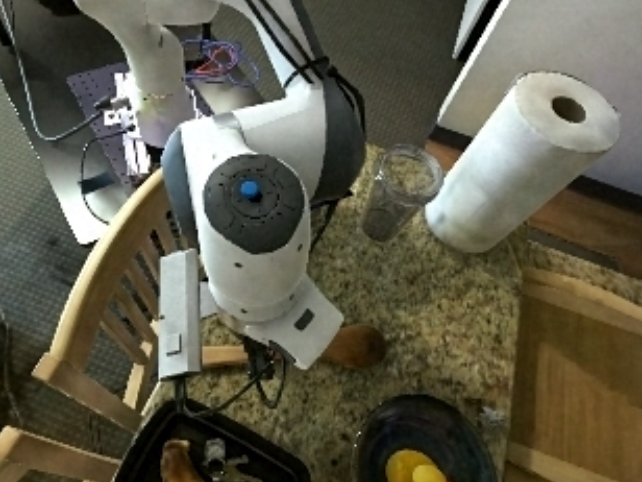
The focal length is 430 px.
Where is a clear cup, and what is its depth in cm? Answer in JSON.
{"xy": [388, 213], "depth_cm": 68.3}
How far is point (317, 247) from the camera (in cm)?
75.2
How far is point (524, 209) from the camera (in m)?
0.649
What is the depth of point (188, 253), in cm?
45.9
